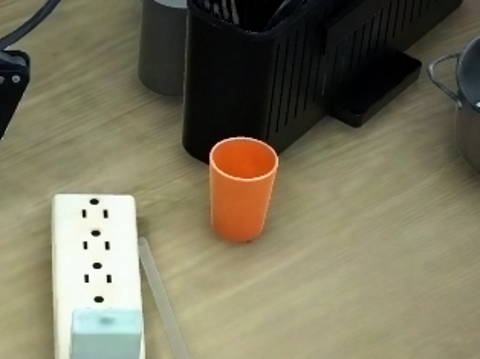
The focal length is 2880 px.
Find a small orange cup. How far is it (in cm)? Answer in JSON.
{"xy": [254, 162], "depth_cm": 171.7}
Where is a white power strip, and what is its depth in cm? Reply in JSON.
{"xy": [107, 229], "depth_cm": 168.1}
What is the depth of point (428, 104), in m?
1.83
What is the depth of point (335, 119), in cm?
181.3
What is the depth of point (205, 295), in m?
1.68
